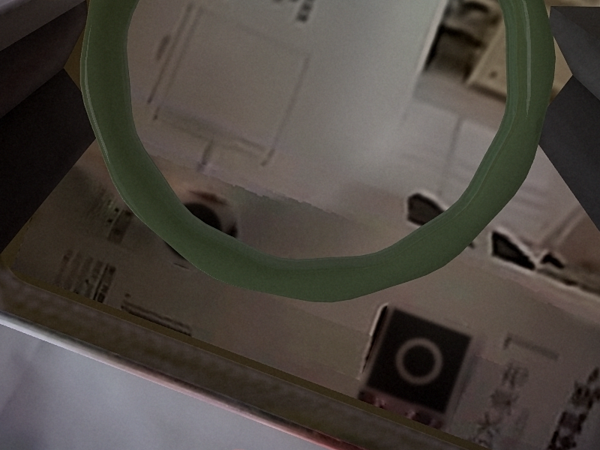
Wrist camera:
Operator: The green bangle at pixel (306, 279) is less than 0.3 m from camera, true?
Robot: yes
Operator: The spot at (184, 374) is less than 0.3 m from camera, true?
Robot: yes
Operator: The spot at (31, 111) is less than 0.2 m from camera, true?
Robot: yes
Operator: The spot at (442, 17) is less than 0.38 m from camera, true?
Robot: yes
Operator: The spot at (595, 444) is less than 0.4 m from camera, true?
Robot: yes
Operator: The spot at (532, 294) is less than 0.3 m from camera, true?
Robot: yes
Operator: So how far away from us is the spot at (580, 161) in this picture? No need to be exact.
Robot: The depth is 0.10 m.
